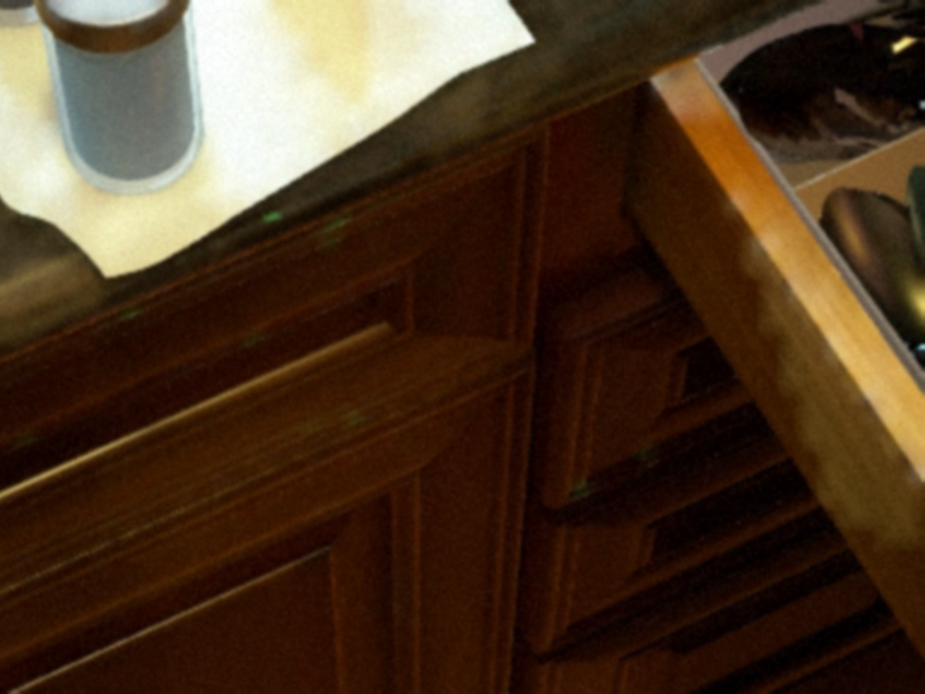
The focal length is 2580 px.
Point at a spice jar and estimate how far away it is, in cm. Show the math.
Location: (157, 100)
Opposite edges: (57, 112), (199, 94)
Size in pixels = √((199 − 57)² + (112 − 94)²) = 143 px
Actual size ≈ 4.1 cm
Distance from the camera = focal length × actual size / size in pixels = 2580 × 4.1 / 143 = 74.0 cm
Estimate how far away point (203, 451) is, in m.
0.919
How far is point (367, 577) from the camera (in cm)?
110.4
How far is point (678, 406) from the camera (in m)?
1.085
